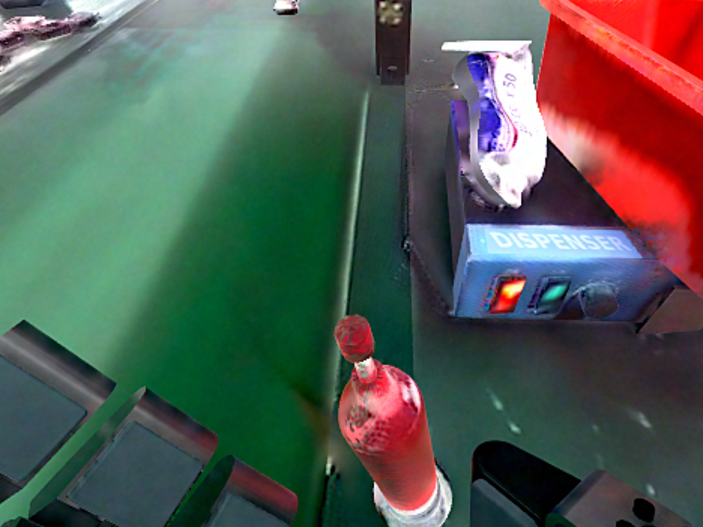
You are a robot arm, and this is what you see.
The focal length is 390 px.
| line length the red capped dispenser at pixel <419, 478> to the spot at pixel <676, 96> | 190 mm. |
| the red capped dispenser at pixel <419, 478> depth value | 138 mm. |
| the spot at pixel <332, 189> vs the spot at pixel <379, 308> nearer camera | The spot at pixel <379, 308>. |
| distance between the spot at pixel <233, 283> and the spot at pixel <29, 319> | 138 mm. |
